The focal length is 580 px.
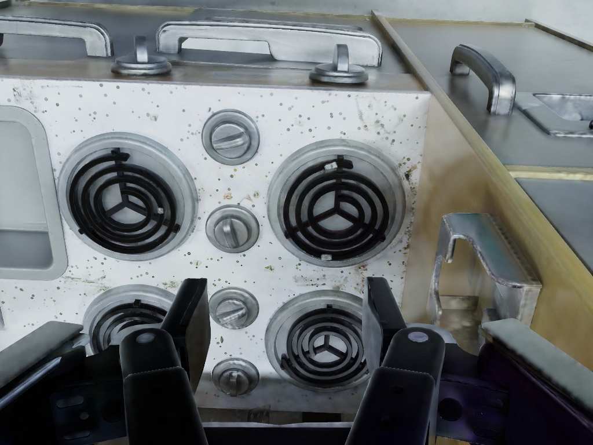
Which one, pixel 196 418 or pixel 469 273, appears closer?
pixel 196 418

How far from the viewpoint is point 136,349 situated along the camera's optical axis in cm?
12.6

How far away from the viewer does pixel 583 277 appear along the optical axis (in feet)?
0.793

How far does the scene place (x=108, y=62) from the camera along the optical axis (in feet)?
1.967

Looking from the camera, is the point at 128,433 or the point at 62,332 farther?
the point at 62,332

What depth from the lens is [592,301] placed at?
22.6 centimetres

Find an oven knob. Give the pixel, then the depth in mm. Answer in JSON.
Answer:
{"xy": [132, 60], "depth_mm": 544}

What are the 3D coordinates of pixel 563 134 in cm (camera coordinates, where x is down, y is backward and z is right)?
(-6.6, -43.0, 19.9)

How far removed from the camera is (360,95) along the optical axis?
0.513 metres

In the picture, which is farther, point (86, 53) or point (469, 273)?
point (86, 53)

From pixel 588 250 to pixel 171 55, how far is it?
48.1 cm

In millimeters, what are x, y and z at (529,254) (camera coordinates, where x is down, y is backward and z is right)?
(15, -281, 114)

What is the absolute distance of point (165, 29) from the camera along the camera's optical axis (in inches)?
24.25

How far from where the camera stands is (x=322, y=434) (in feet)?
0.332

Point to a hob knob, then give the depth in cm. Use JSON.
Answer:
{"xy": [230, 233], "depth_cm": 55.5}

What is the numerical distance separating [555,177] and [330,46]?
340mm

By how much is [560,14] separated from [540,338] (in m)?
1.054

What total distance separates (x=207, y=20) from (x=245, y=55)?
0.055 meters

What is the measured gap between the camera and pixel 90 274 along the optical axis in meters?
0.605
